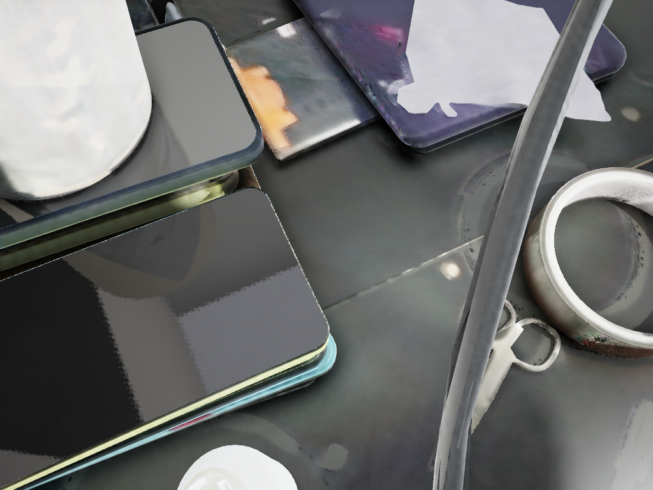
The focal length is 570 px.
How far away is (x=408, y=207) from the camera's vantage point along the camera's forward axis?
29.4cm

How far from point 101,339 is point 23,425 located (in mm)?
37

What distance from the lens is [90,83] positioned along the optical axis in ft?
0.591

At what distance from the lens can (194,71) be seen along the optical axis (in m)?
0.245

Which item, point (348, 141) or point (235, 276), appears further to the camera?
point (348, 141)

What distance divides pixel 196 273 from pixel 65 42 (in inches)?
3.63

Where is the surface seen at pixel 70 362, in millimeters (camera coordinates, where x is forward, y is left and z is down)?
(205, 91, 42)

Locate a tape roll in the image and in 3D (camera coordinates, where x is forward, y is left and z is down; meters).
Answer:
(536,244), at (0.267, -0.098, 0.000)

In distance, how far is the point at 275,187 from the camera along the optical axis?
0.974 feet

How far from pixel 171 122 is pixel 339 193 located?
0.096 metres

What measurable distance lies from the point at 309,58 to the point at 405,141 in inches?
3.03

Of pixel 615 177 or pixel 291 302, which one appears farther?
pixel 615 177

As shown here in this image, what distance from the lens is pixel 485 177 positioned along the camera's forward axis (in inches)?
11.86

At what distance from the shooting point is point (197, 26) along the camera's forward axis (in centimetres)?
25.5

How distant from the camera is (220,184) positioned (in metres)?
0.252

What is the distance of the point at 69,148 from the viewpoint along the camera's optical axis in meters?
0.196

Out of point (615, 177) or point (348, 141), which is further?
point (348, 141)

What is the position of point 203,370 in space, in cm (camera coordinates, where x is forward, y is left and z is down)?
(20.5, 4.4, 4.5)

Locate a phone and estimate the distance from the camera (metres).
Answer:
[189,115], 0.236 metres

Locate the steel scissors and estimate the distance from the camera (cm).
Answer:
[501,342], 26.4 cm
